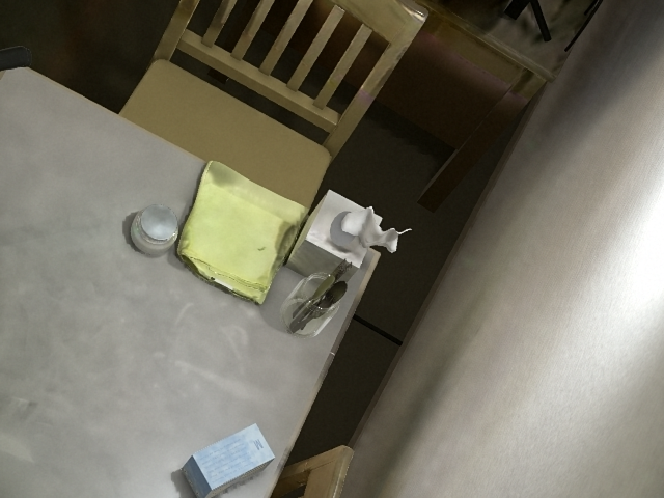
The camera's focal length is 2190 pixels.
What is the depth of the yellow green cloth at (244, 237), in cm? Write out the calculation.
Physical size ≈ 18.6 cm
Edge pixels: (191, 210), (286, 258)
Apparent size = √((286 − 191)² + (258 − 210)²) = 106 px
Depth = focal length × physical size ÷ apparent size = 2190 × 18.6 ÷ 106 = 384.3 cm
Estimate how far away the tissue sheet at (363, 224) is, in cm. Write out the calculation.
Physical size ≈ 10.3 cm
Edge pixels: (346, 214), (397, 244)
Apparent size = √((397 − 346)² + (244 − 214)²) = 59 px
Depth = focal length × physical size ÷ apparent size = 2190 × 10.3 ÷ 59 = 382.3 cm
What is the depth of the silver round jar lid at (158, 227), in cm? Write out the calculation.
Physical size ≈ 6.9 cm
Edge pixels: (158, 204), (158, 242)
Apparent size = 242 − 204 = 38 px
Depth = focal length × physical size ÷ apparent size = 2190 × 6.9 ÷ 38 = 397.7 cm
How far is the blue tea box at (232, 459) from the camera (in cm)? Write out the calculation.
Physical size ≈ 14.8 cm
Edge pixels: (188, 482), (267, 443)
Apparent size = √((267 − 188)² + (482 − 443)²) = 88 px
Depth = focal length × physical size ÷ apparent size = 2190 × 14.8 ÷ 88 = 368.3 cm
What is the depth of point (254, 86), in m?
4.313
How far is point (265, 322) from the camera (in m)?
3.840
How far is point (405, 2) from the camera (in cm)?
401.1
